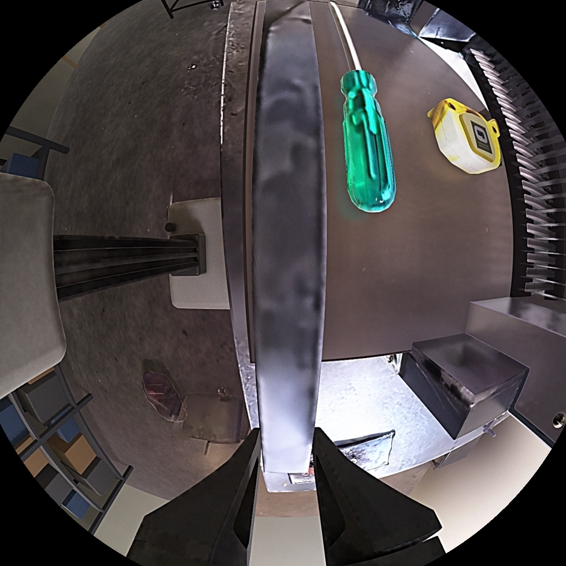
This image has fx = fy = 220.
Relative to the camera, the yellow tape measure at (x=452, y=122) sits at a depth of three inches.
A string stretched from the green screwdriver at (x=365, y=130) to the yellow tape measure at (x=452, y=122) would measure three inches.
The distance from the camera to the green screwdriver at (x=365, y=130) comes out to three inches.
The difference in camera distance, point (x=388, y=275) minus the grey ruler at (x=283, y=403), is one inch.
In this image, the depth of point (x=44, y=255) is roughly four inches.
The Euclidean distance from point (x=268, y=94) to the grey ruler at (x=283, y=403) measures five inches.
